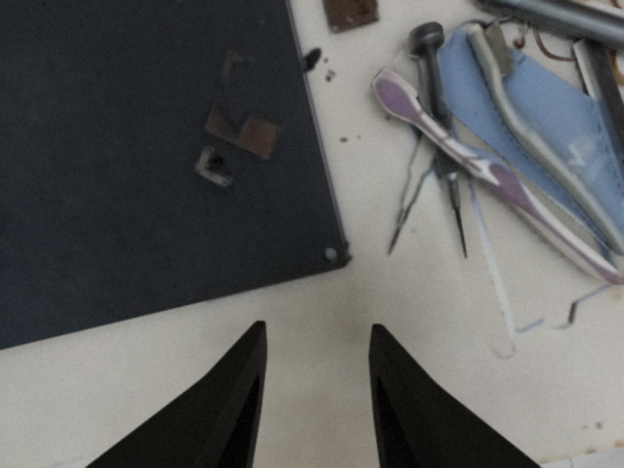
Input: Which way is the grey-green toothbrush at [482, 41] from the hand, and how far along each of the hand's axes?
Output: 86 mm right; 82 mm up; 136 mm forward
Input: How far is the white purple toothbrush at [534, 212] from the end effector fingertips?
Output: 152 mm
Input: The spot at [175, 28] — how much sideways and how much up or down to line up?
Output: 79 mm left; 88 mm up
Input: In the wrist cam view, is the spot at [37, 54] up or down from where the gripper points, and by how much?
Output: 76 mm up
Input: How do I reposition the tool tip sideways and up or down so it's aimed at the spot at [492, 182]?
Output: 93 mm right; 15 mm up
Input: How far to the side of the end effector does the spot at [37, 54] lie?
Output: 151 mm left
